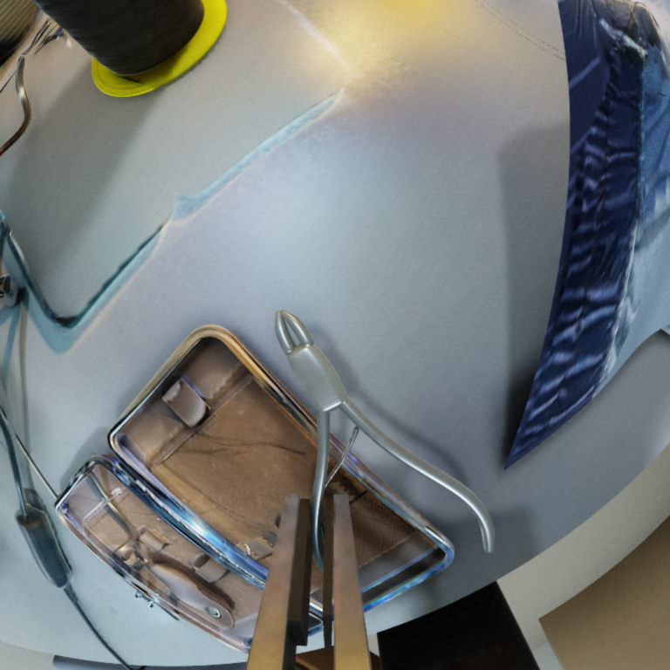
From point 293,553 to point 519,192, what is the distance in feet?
0.498

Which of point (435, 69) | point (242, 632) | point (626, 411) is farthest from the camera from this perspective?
point (242, 632)

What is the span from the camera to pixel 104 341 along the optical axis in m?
0.128

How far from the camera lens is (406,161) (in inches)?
4.62

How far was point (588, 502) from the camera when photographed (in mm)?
150

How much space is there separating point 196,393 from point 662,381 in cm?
25.4

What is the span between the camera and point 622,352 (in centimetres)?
12.1

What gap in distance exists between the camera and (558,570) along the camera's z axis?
3.615ft

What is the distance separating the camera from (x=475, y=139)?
0.115 m

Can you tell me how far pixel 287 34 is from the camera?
0.105 metres

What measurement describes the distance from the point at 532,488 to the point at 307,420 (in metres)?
0.127

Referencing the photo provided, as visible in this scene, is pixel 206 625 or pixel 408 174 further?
pixel 206 625

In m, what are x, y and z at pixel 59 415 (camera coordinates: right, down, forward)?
(-0.144, 0.042, 0.134)

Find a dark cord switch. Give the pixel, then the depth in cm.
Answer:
(36, 523), 13.3 cm

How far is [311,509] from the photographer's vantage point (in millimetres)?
93

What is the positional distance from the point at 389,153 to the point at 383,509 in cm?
14.9

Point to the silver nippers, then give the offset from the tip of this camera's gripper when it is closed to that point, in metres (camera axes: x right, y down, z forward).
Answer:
[319, 369], offset (0.001, -0.051, -0.012)

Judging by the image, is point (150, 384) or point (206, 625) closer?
point (150, 384)

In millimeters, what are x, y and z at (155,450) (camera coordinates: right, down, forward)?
(-82, 53, 134)
